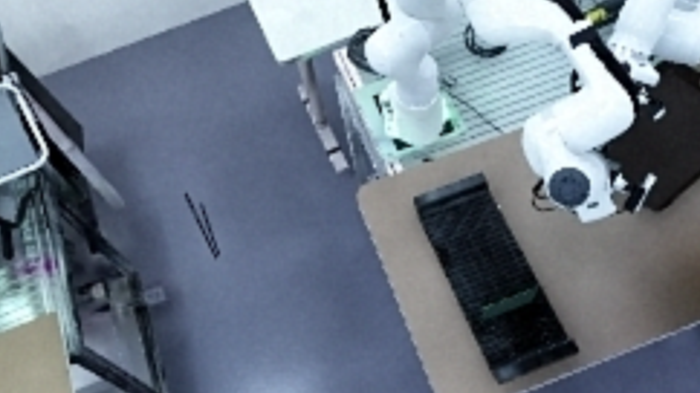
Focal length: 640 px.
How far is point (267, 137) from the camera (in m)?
2.851
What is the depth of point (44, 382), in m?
1.562
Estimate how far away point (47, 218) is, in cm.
177.6
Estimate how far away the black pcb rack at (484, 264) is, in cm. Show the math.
Physical size ≈ 47.7 cm
Edge pixels: (447, 185), (539, 369)
Size in pixels = √((539 − 447)² + (369 − 185)²) = 206 px
Distance = focal length × physical size / size in pixels = 640 × 47.7 / 206 = 148.2 cm
